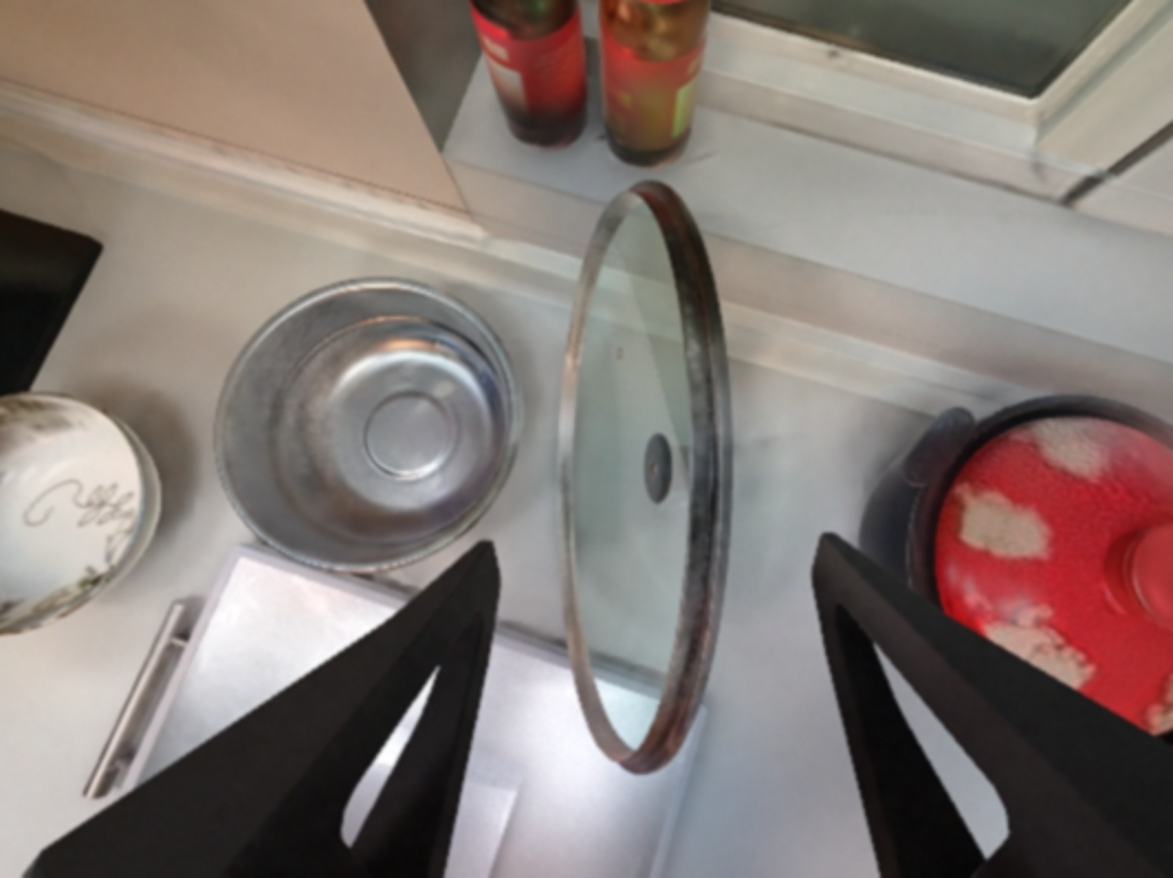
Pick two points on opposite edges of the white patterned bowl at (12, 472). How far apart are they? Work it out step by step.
Real size ≈ 17.7 cm
Opposite edges: (48, 392), (48, 624)
Size in pixels = 624 - 392 = 232 px
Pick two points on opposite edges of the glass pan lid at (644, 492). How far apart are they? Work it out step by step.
Real size ≈ 25.4 cm
Opposite edges: (644, 180), (644, 774)
Size in pixels = 774 - 180 = 594 px
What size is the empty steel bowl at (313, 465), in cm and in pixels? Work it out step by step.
Real size ≈ 22.8 cm
Opposite edges: (257, 536), (479, 314)
Size in pixels = sqrt((479 - 257)^2 + (536 - 314)^2) = 314 px
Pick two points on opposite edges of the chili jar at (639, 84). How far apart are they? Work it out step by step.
Real size ≈ 5.6 cm
Opposite edges: (603, 84), (699, 84)
Size in pixels = 699 - 603 = 96 px
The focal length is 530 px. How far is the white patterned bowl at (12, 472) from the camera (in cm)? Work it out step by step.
Distance = focal length * real size / size in pixels = 530 * 17.7 / 232 = 40.4 cm
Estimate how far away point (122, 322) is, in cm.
48.0
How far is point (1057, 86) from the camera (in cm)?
31.7
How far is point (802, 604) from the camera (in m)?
0.455
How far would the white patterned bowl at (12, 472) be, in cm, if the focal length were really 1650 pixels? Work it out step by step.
Distance = focal length * real size / size in pixels = 1650 * 17.7 / 232 = 125.9 cm
